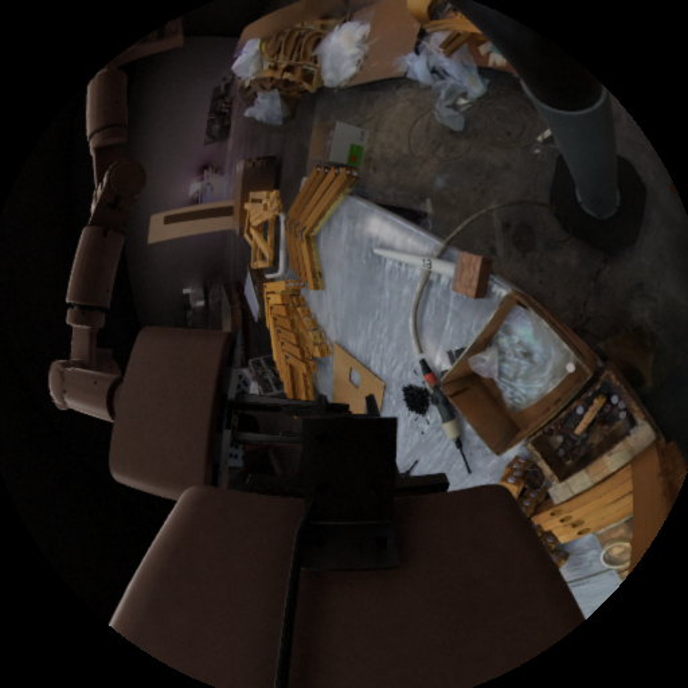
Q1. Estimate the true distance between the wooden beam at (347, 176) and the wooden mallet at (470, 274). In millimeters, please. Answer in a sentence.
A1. The actual distance between the wooden beam at (347, 176) and the wooden mallet at (470, 274) is close to 547 millimeters.

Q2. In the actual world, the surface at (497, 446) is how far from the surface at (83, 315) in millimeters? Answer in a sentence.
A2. A string stretched from the surface at (497, 446) to the surface at (83, 315) would measure 676 millimeters.

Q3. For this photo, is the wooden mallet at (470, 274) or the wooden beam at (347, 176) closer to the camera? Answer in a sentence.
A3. Comparing the wooden mallet at (470, 274) and the wooden beam at (347, 176), the smaller distance from the camera belongs to the wooden mallet.

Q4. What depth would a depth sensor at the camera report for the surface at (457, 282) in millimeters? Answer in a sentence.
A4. The surface at (457, 282) appears at a camera distance of 486 millimeters.

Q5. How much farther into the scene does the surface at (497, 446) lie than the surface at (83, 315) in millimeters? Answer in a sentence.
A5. Relative to the camera, the surface at (497, 446) is deeper than the surface at (83, 315) by 216 millimeters.

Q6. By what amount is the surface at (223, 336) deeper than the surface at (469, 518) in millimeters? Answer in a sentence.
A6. From the viewpoint, the surface at (223, 336) is farther than the surface at (469, 518) by approximately 126 millimeters.

